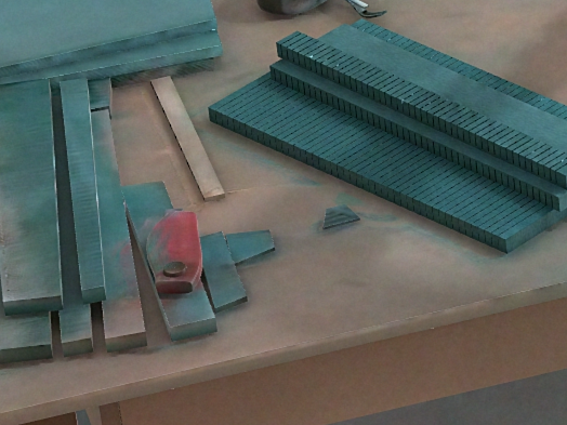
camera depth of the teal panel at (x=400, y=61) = 4.37 meters
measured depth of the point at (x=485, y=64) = 4.41 meters
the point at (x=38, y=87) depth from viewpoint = 4.41 meters
